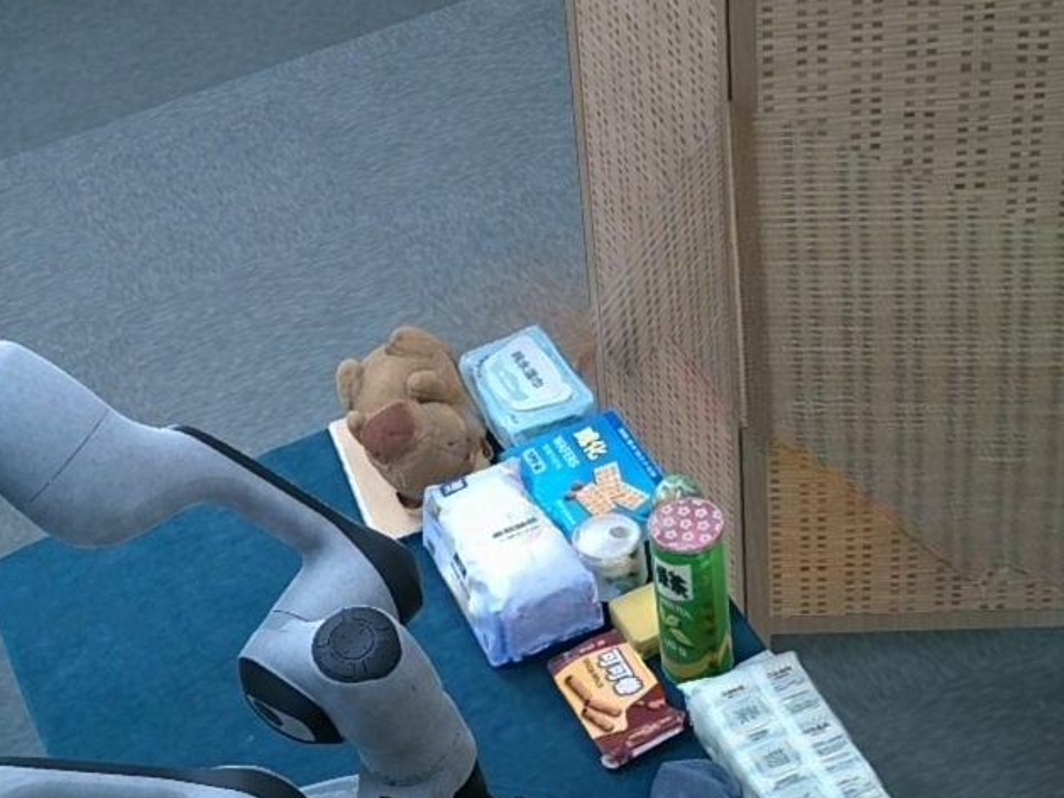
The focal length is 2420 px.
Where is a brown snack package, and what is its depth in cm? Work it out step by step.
Pixel: (609, 714)
Opposite edges: (578, 716), (651, 674)
Apparent size = √((651 − 578)² + (716 − 674)²) = 84 px
Physical size ≈ 8.6 cm
Depth = focal length × physical size / apparent size = 2420 × 8.6 / 84 = 247.8 cm
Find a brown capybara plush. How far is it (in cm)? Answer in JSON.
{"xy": [430, 411], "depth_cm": 263.2}
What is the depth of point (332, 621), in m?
1.893
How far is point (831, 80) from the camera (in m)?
2.813
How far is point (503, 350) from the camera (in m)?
2.789
